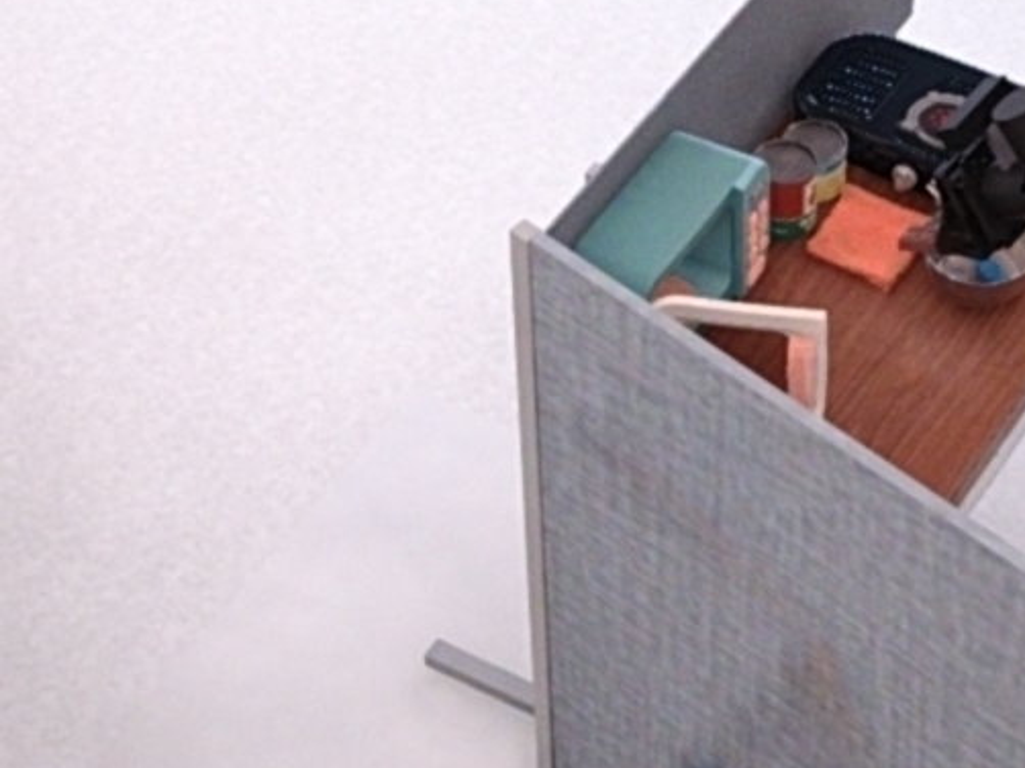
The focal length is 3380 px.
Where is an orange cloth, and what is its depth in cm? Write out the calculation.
Position in the image: (858, 235)
Endpoints: (827, 216), (914, 257)
Span in pixels = √((914 − 827)² + (257 − 216)²) = 96 px
True span ≈ 10.2 cm
Distance from the camera = focal length × true span / span in pixels = 3380 × 10.2 / 96 = 359.1 cm
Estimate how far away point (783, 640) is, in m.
3.21
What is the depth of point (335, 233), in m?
4.43
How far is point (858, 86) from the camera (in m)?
3.52
